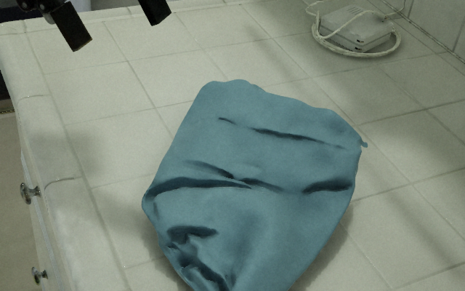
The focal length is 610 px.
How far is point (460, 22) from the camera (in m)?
0.90
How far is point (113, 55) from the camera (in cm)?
82.8
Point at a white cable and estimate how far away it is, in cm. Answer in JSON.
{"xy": [375, 13], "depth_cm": 90.7}
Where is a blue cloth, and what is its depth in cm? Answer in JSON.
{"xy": [256, 198], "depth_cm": 54.2}
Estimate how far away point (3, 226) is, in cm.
176.5
